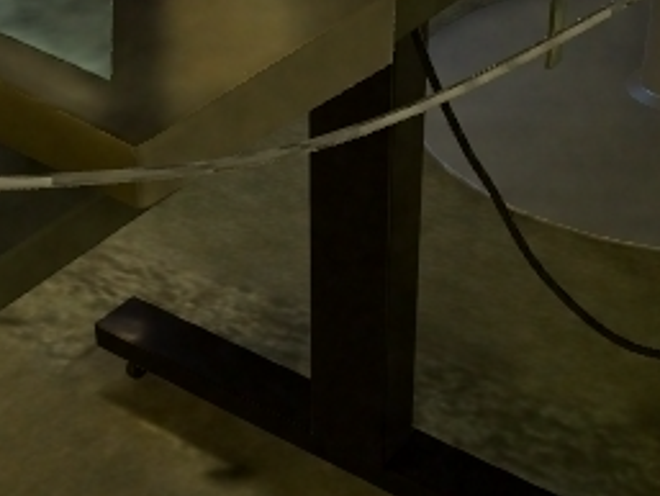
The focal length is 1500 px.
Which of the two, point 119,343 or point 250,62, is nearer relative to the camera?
point 250,62

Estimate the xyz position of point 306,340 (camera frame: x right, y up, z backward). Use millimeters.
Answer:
(-25, -98, -1600)

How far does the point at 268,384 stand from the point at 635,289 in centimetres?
47.1

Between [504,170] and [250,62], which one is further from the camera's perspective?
[504,170]

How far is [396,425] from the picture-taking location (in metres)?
1.339

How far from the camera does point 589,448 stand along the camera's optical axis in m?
1.470

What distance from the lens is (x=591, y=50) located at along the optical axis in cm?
211.4

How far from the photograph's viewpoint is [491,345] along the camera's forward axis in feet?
5.242

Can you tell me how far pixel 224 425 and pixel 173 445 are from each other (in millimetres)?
58

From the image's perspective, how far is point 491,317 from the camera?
1.638m

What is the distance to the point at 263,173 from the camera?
73.86 inches

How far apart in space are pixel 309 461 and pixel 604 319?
38.7 cm

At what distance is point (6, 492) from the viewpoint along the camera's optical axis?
55.18 inches

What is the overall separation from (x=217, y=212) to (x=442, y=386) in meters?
0.405

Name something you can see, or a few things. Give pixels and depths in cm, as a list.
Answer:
- flat rectangular box (211, 14): 50.8 cm

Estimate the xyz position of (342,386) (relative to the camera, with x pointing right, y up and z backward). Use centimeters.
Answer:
(1.1, -12.1, -132.5)

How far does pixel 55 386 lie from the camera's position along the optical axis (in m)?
1.529
